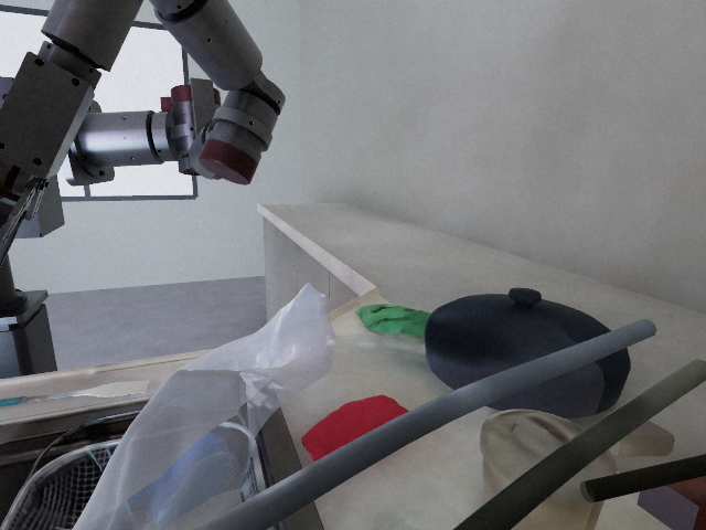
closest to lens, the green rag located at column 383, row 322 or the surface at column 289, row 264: green rag located at column 383, row 322
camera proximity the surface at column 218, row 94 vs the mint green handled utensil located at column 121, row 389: mint green handled utensil located at column 121, row 389
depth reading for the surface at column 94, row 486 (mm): 429
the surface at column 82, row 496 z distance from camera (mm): 420
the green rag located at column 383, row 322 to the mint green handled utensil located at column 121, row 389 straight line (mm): 399
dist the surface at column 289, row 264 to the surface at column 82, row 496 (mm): 1545
